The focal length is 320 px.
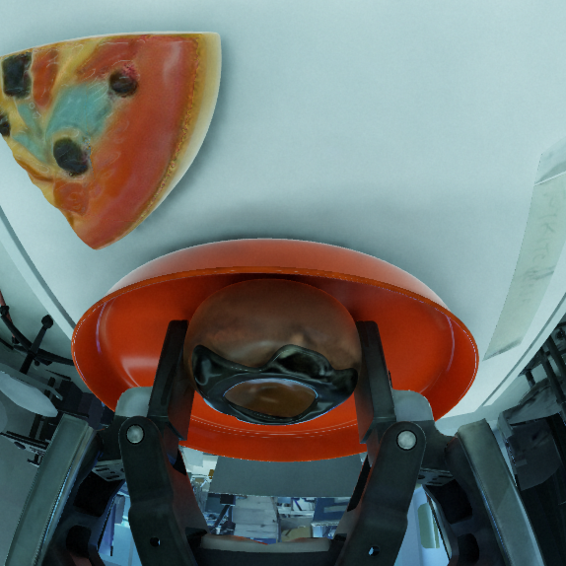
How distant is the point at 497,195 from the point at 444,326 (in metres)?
0.06

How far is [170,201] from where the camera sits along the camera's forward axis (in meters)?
0.09

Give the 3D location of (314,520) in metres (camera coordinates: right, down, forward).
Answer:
(0.121, 0.962, 1.028)

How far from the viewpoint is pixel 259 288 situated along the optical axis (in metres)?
0.09

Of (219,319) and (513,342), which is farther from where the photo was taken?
(513,342)

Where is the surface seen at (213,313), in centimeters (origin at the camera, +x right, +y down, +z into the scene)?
(-2.0, 0.9, 8.8)

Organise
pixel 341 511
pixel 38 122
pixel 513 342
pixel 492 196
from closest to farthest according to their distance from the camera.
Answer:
1. pixel 38 122
2. pixel 492 196
3. pixel 513 342
4. pixel 341 511

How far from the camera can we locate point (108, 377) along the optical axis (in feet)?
0.47

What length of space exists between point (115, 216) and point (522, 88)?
0.11 metres

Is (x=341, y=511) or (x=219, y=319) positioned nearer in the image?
(x=219, y=319)

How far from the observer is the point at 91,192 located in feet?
0.21

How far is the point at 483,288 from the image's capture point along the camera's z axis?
4.22 inches

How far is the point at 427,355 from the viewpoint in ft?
0.44

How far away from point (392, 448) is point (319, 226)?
6.4 centimetres

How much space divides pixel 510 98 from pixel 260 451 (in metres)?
0.23

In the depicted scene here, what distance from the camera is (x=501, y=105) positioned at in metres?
0.06

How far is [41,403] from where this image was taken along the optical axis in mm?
1291
